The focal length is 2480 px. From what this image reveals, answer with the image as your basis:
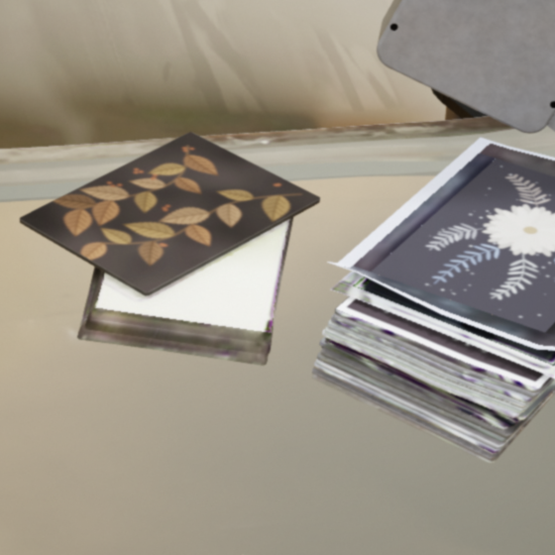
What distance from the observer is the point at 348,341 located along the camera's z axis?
149.5 centimetres

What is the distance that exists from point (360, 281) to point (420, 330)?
5.8 centimetres

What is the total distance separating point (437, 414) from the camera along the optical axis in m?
1.479

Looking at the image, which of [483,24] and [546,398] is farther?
[483,24]

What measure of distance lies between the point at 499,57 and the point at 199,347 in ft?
0.931

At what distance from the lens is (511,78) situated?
1.640 m

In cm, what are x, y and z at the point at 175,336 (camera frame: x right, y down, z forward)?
(-6.3, 3.7, 154.9)

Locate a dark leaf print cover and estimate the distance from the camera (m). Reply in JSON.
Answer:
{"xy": [166, 229], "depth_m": 1.628}

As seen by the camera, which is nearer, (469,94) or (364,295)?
(364,295)

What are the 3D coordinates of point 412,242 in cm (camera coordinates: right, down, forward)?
(8.5, -2.2, 155.3)

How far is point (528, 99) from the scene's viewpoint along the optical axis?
164.6 centimetres

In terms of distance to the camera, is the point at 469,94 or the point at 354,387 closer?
the point at 354,387

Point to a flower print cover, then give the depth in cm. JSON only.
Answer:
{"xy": [475, 256], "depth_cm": 154.2}

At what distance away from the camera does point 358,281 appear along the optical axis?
1518 millimetres

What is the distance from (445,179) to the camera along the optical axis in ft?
5.318

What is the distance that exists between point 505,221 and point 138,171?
26.6cm

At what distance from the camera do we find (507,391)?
144.6 cm

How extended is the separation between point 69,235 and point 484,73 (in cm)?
29.3

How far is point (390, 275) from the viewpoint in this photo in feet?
4.987
